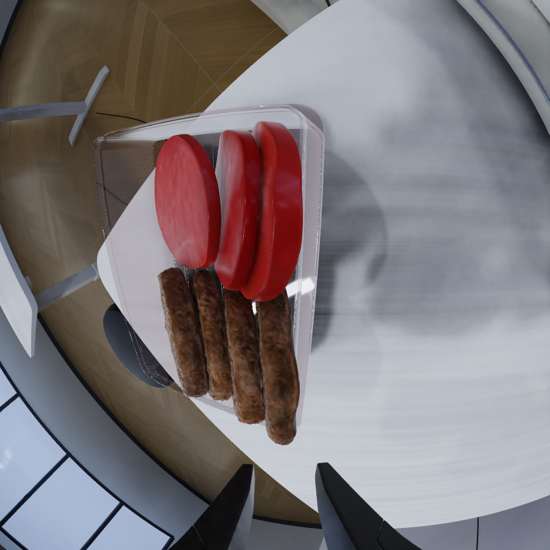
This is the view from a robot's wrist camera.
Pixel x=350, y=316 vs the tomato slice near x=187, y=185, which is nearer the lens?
the tomato slice near x=187, y=185
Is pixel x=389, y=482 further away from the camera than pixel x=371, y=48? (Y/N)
Y
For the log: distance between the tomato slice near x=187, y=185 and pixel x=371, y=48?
0.125 metres
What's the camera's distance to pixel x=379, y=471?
0.236 metres
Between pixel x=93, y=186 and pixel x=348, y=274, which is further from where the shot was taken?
pixel x=93, y=186
